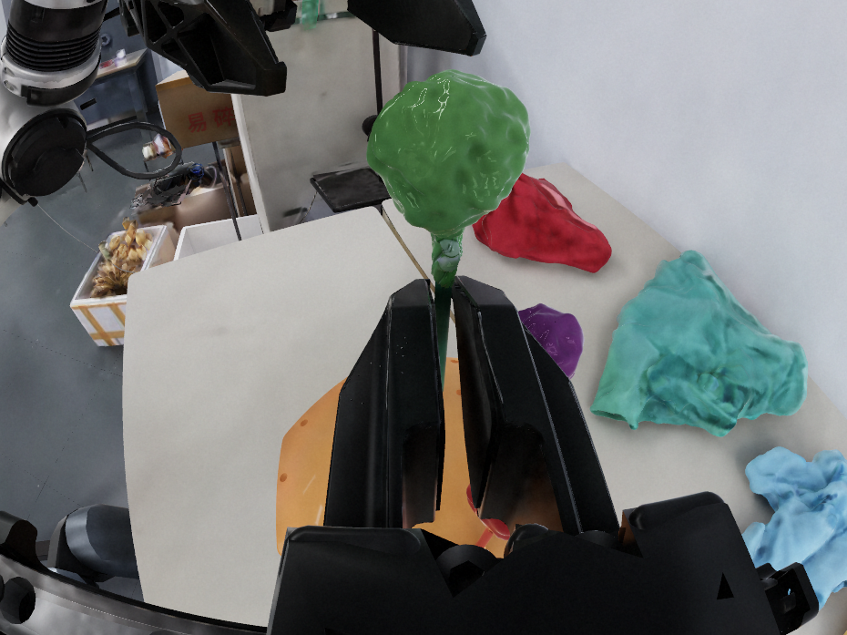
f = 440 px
Can you confirm the teal green cloth at pixel (690, 379) lies to the right of the end effector?
Options: Yes | No
=> Yes
How much further along its pointing direction must the tool tip go to reach the level of the teal green cloth at pixel (690, 379)?
Options: 1.6 inches | 3.3 inches | 15.1 inches | 7.1 inches
=> 7.1 inches
